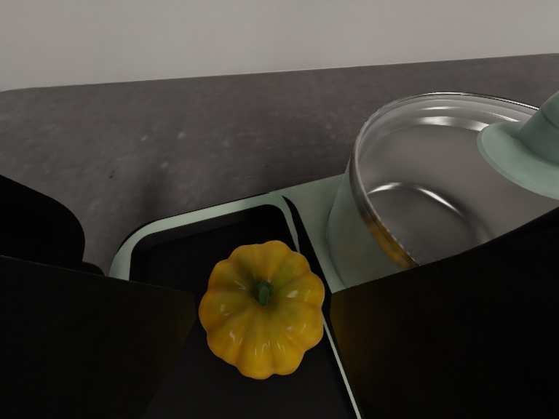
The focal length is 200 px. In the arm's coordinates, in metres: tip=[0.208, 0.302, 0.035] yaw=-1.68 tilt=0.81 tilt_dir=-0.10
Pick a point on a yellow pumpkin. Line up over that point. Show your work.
Yellow pumpkin: pixel (261, 297)
Going straight down, the gripper lands at: (268, 312)
Gap right in the picture ≈ -0.003 m
Gap up in the picture ≈ 0.005 m
Picture right, in the arm's axes = (cos(yaw), sin(yaw)) = (cos(-1.68), sin(-1.68)) = (-0.109, -0.994)
Picture up, in the arm's axes = (-sin(yaw), cos(yaw)) = (0.994, -0.109)
Move = gap right × picture right + gap up × picture up = -0.003 × (-0.109, -0.994) + 0.005 × (0.994, -0.109) = (0.005, 0.002) m
Goal = tip + move = (0.208, 0.302) + (0.005, 0.002) = (0.213, 0.304) m
Distance to move = √(0.005² + 0.002²) = 0.005 m
Lined up before moving (within 0.02 m)? 0.005 < 0.02, so yes
